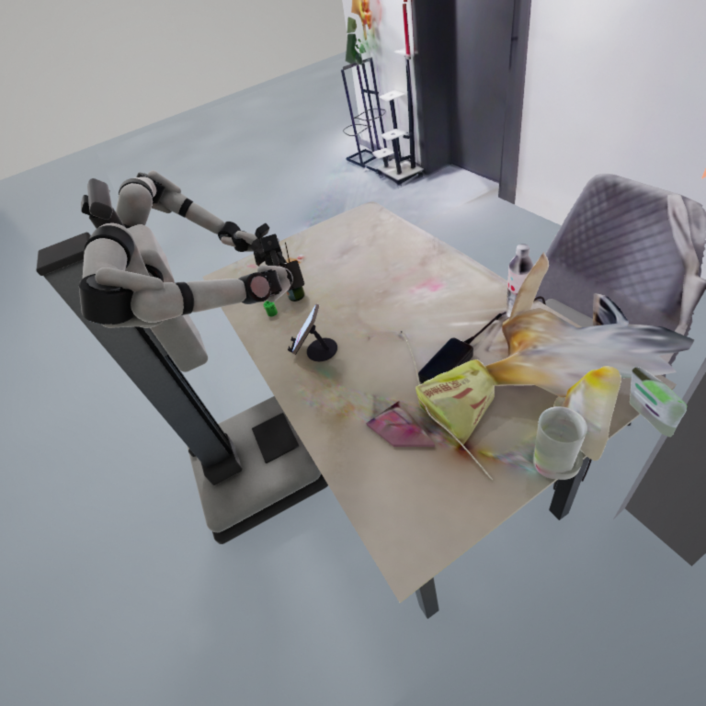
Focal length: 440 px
Operator: Check if the plastic bag at <536, 335> is closer to camera than the black phone stand at <319, 350>.
Robot: Yes.
Operator: Could you tell me how far apart the plastic bag at <536, 335> and the yellow green package at <470, 398> really are? Use a full sentence.
Robot: Between the plastic bag at <536, 335> and the yellow green package at <470, 398>, the distance is 0.25 meters.
Operator: Estimate the camera's range to the yellow green package at <470, 398>. Use a full sentence.
Robot: The distance from the camera to the yellow green package at <470, 398> is 1.06 meters.
Operator: Distance from camera to the translucent cylindrical container at <566, 427>: does it exceed 0.58 meters?
Robot: Yes.
Operator: For this image, determine the depth of the flat pink slab at <392, 418>. Use a full sentence.
Robot: Looking through the camera, the flat pink slab at <392, 418> is about 1.13 meters away.
Operator: Does the camera see the spot at <169, 413> from a shorter distance than the spot at <206, 477>?
Robot: Yes.
